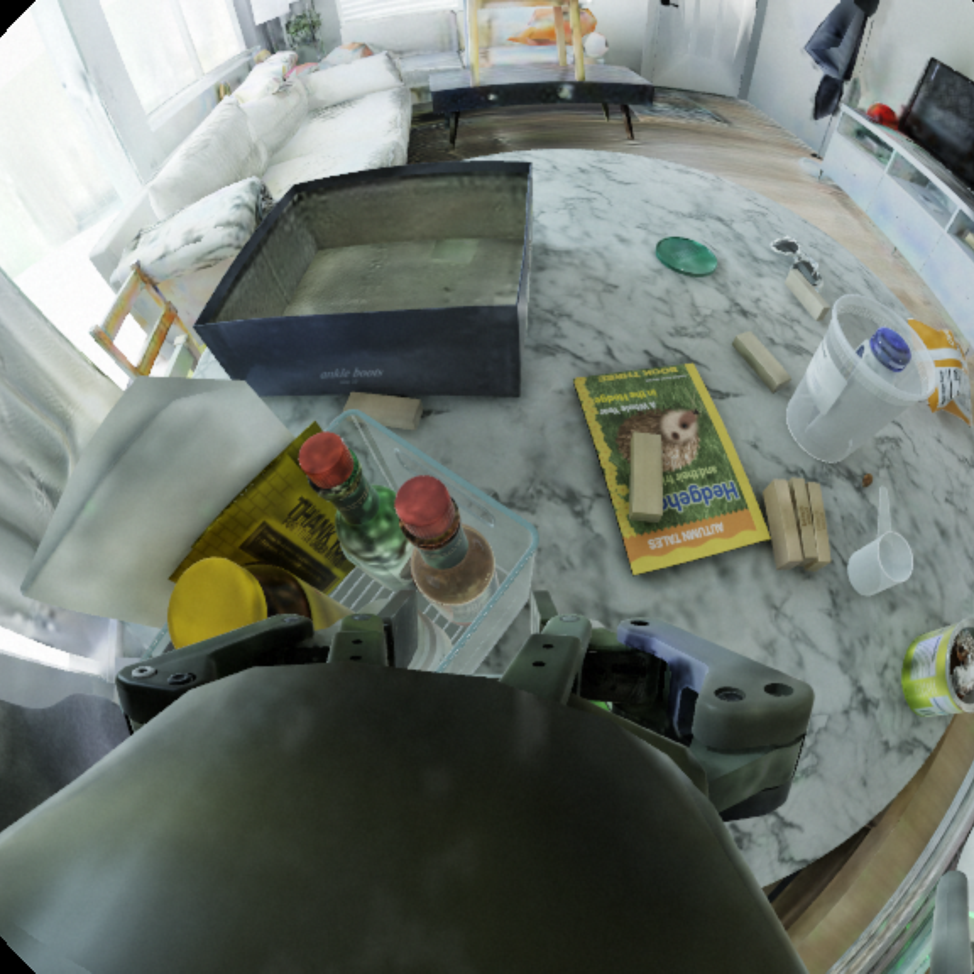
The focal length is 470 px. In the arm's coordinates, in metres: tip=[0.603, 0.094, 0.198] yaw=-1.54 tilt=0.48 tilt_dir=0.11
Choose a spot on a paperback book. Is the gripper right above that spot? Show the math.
Paperback book: pixel (709, 504)
Where the gripper would land: (500, 659)
Offset right in the image ≈ 0.178 m
Offset up in the image ≈ 0.119 m
Image right, in the arm's axes = (cos(yaw), sin(yaw)) = (cos(-1.54), sin(-1.54)) = (0.031, -1.000)
Image up, in the arm's axes = (-sin(yaw), cos(yaw)) = (1.000, 0.031)
Move = offset right * image right + offset up * image up = 0.178 * (0.031, -1.000) + 0.119 * (1.000, 0.031) = (0.125, -0.174) m
Target = tip + move = (0.603, 0.094) + (0.125, -0.174) = (0.728, -0.080) m
Distance to move = sqrt(0.125^2 + (-0.174)^2) = 0.214 m
Lined up (within 0.02 m)? 0.214 >= 0.02, so no
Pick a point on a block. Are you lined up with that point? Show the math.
Block: pixel (787, 552)
Where the gripper would land: (500, 659)
Offset right in the image ≈ 0.235 m
Offset up in the image ≈ 0.067 m
Image right, in the arm's axes = (cos(yaw), sin(yaw)) = (cos(-1.54), sin(-1.54)) = (0.031, -1.000)
Image up, in the arm's axes = (-sin(yaw), cos(yaw)) = (1.000, 0.031)
Move = offset right * image right + offset up * image up = 0.235 * (0.031, -1.000) + 0.067 * (1.000, 0.031) = (0.074, -0.233) m
Target = tip + move = (0.603, 0.094) + (0.074, -0.233) = (0.677, -0.139) m
Distance to move = sqrt(0.074^2 + (-0.233)^2) = 0.244 m
Lined up (within 0.02 m)? 0.244 >= 0.02, so no
